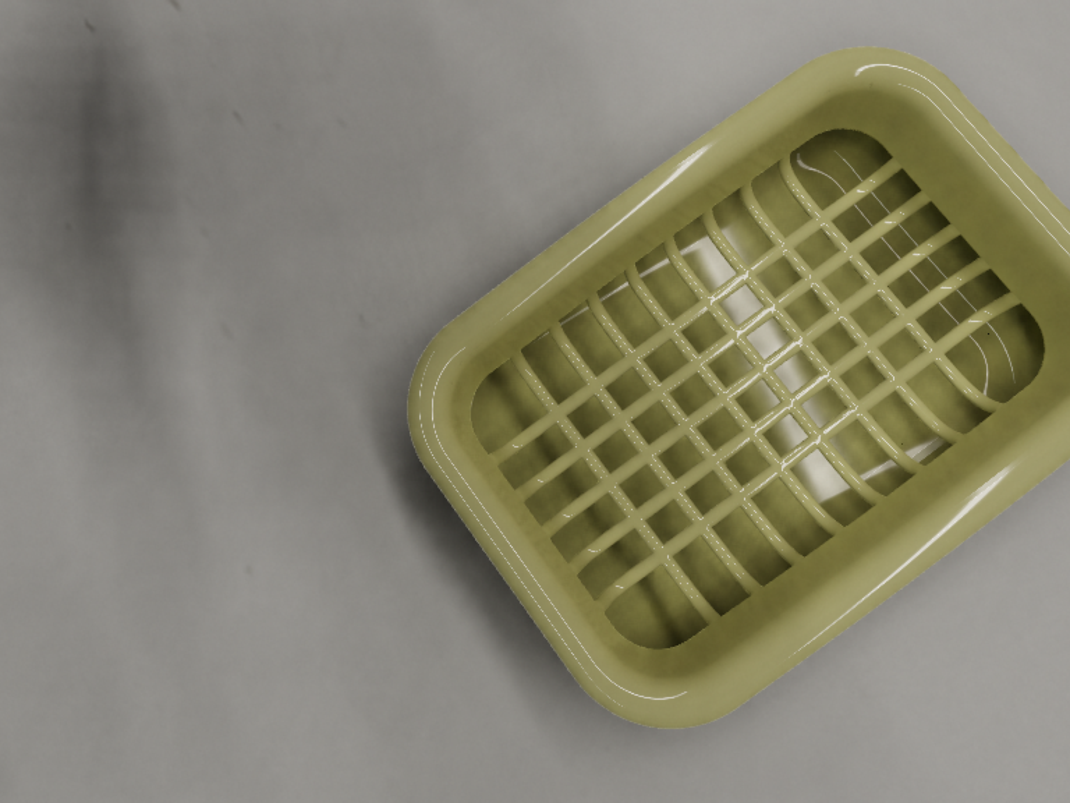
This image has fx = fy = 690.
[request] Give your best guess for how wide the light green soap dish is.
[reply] 85 mm
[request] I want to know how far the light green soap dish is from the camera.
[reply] 129 mm
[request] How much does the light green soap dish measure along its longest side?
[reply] 121 mm
